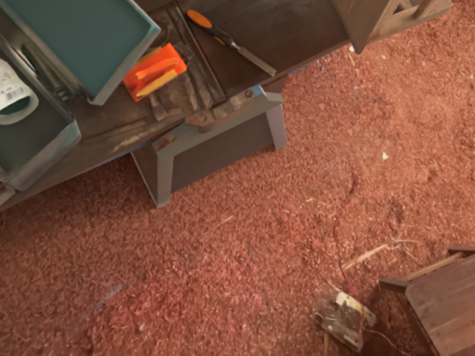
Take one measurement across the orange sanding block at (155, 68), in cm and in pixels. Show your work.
Actual size ≈ 14.8 cm
Endpoints: (126, 87), (178, 55)
Size in the image = √((178 − 126)² + (87 − 55)²) = 61 px
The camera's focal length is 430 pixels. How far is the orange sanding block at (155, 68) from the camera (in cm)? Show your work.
Depth = focal length × actual size ÷ size in the image = 430 × 14.8 ÷ 61 = 104.3 cm
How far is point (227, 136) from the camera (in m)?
1.42
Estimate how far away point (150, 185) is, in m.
1.72
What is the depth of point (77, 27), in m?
1.00
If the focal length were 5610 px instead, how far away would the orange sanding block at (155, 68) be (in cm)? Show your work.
Depth = focal length × actual size ÷ size in the image = 5610 × 14.8 ÷ 61 = 1361.1 cm
